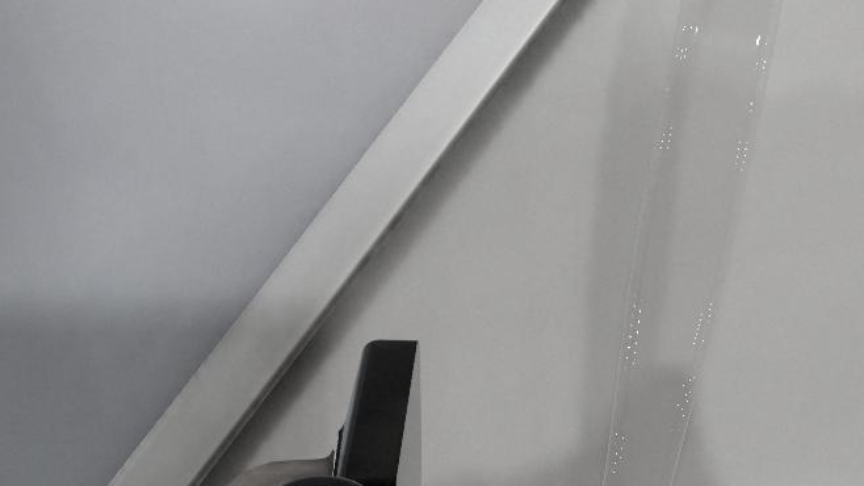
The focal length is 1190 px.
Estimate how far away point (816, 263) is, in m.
0.254
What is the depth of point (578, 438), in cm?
24.4
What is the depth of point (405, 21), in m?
0.233
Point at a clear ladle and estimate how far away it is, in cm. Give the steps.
Pixel: (644, 424)
Opposite edges: (638, 229), (733, 247)
Apparent size = sqrt((733 - 638)^2 + (247 - 229)^2) = 97 px
Actual size ≈ 1.8 cm
Depth = focal length * actual size / apparent size = 1190 * 1.8 / 97 = 22.1 cm
